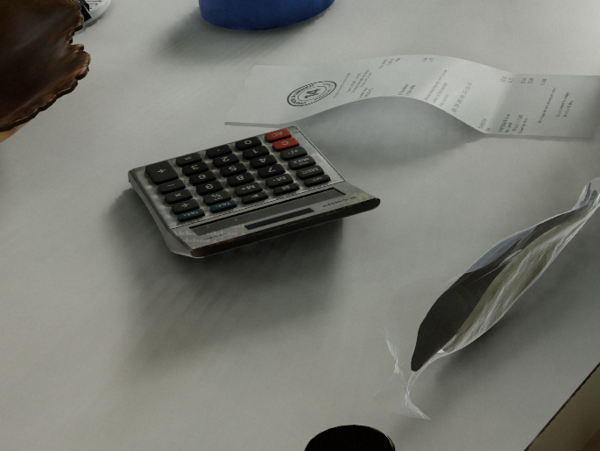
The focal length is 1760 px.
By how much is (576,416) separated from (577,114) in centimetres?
27.3

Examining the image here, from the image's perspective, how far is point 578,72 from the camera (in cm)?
106.2

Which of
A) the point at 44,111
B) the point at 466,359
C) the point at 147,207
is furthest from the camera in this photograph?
the point at 44,111

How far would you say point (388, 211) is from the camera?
0.943 metres

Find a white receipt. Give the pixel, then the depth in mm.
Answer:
[298,87], 1089 mm

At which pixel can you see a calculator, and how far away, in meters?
(278, 203), 0.929 meters

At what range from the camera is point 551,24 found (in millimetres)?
1128

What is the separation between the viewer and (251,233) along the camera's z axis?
0.880 meters

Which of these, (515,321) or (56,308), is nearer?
(515,321)

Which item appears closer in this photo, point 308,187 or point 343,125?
point 308,187

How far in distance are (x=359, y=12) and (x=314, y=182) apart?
0.884 feet

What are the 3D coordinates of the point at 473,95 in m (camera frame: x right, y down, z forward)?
(0.102, -0.077, 1.035)

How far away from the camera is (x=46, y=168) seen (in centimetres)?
103.8

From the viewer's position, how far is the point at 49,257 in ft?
3.100

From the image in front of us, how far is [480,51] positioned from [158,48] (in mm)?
218

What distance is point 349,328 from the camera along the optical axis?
0.848 metres

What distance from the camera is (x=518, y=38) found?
1.115 m

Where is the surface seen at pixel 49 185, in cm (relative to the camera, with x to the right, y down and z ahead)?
(-14.5, -2.3, 101.8)

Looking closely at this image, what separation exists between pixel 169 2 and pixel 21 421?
495 millimetres
